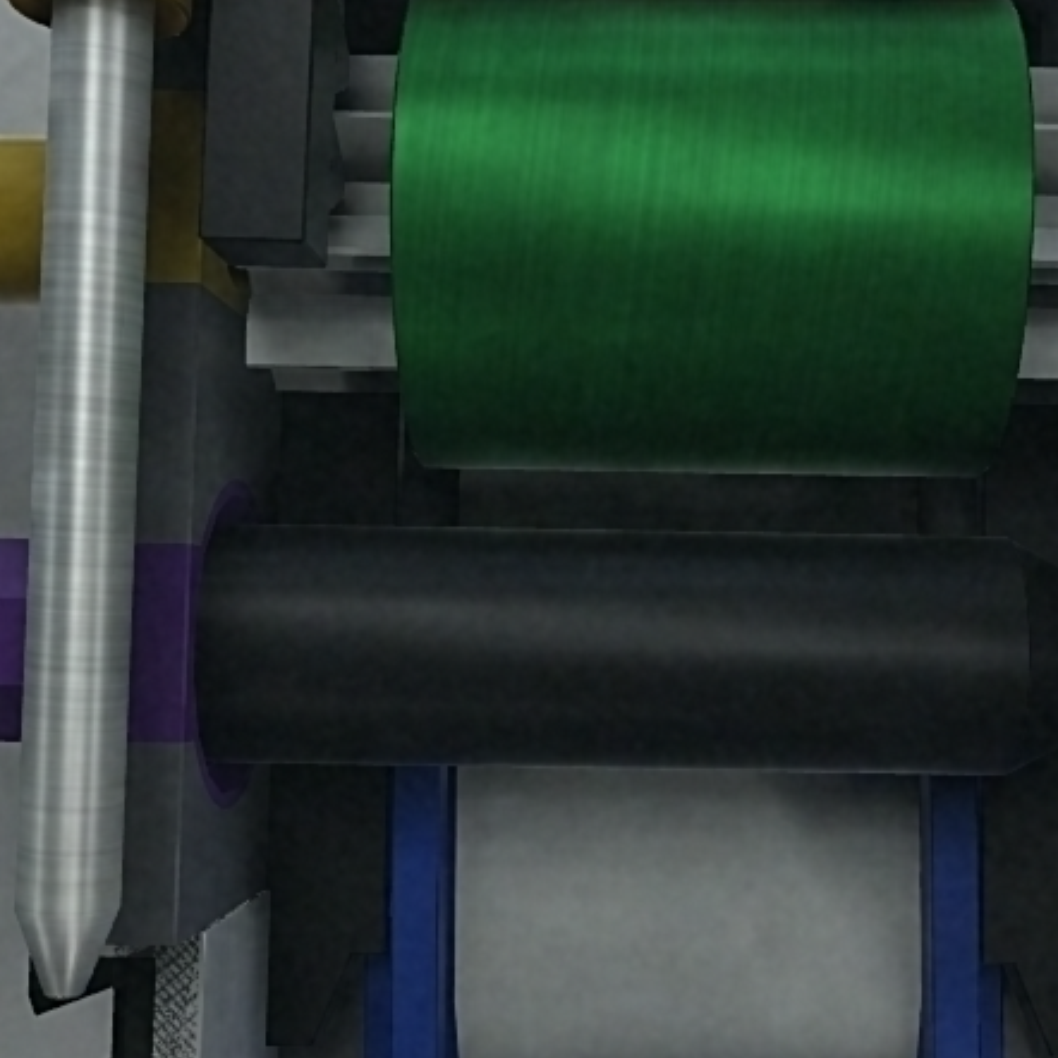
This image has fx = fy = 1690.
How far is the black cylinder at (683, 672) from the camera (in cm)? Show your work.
Real span ≈ 2.3 cm
Endpoints: (682, 770), (686, 531)
Span in the image = √((686 − 682)² + (770 − 531)²) = 239 px
Distance from the camera = focal length × real span / span in the image = 1690 × 2.3 / 239 = 16.3 cm
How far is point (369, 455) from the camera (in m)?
0.189
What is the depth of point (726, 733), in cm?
16.1
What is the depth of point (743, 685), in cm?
15.9
